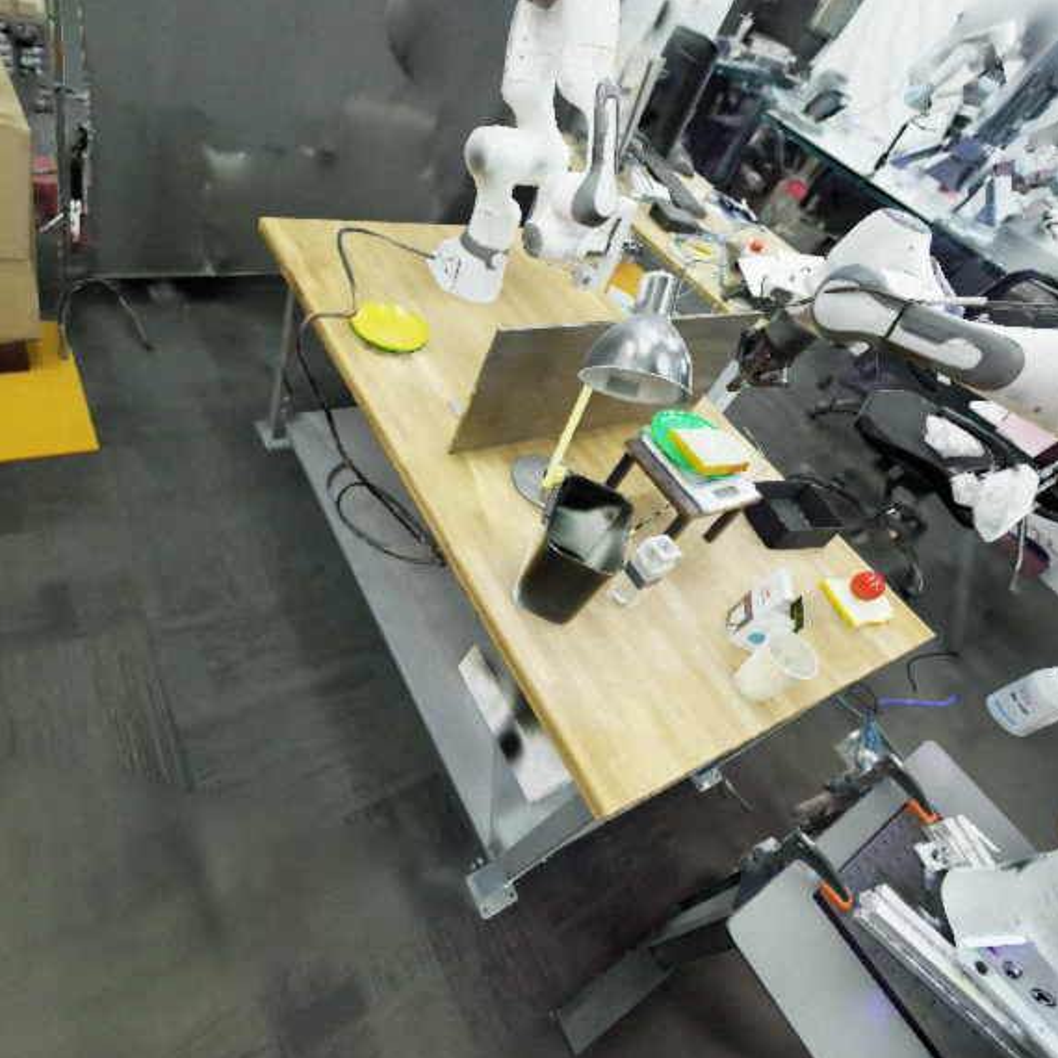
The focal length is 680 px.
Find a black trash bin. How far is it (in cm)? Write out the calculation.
Location: (567, 531)
Edge pixels: (549, 623), (604, 484)
Size in pixels = √((604 - 549)² + (623 - 484)²) = 149 px
Physical size ≈ 24.4 cm
Depth = focal length × physical size / size in pixels = 680 × 24.4 / 149 = 111.4 cm
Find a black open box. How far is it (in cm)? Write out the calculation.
Location: (812, 516)
Edge pixels: (744, 516), (838, 516)
Size in pixels = 838 - 744 = 94 px
Physical size ≈ 20.0 cm
Depth = focal length × physical size / size in pixels = 680 × 20.0 / 94 = 144.7 cm
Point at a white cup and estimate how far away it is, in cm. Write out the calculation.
Location: (787, 667)
Edge pixels: (735, 680), (809, 646)
Size in pixels = √((809 - 735)² + (680 - 646)²) = 81 px
Physical size ≈ 12.7 cm
Depth = focal length × physical size / size in pixels = 680 × 12.7 / 81 = 106.6 cm
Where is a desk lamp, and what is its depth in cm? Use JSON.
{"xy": [626, 349], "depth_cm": 87.9}
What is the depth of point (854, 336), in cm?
87.2
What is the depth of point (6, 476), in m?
1.84
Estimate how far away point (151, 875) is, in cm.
134.0
